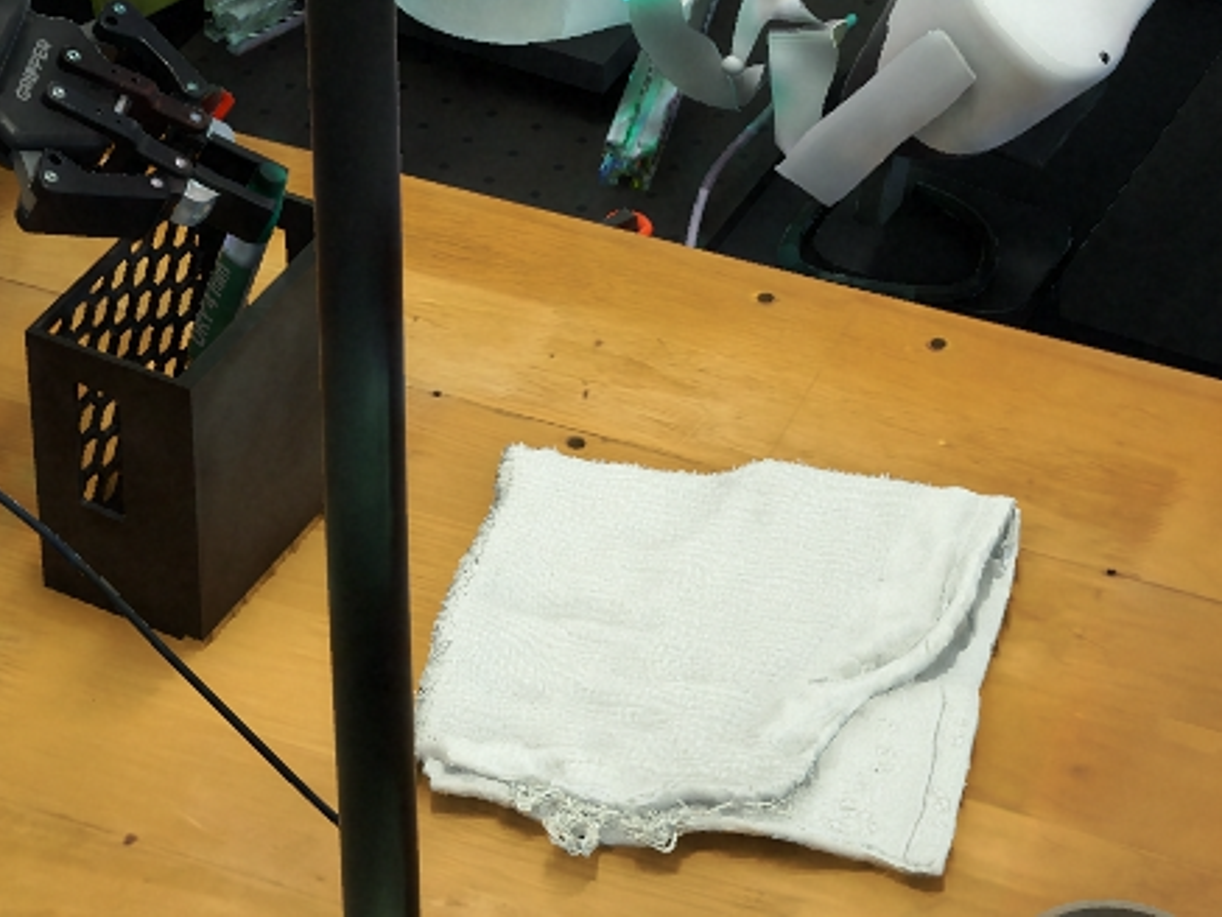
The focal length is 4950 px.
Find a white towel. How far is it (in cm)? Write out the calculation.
Position in the image: (854, 596)
Endpoints: (433, 642), (984, 676)
Span in the image = √((984 - 433)² + (676 - 642)²) = 552 px
True span ≈ 22.3 cm
Distance from the camera = focal length × true span / span in the image = 4950 × 22.3 / 552 = 200.0 cm
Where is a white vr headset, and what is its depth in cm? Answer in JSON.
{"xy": [1019, 18], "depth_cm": 222.6}
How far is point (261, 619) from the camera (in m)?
2.048
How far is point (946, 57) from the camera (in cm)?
223.3
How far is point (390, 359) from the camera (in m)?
1.579
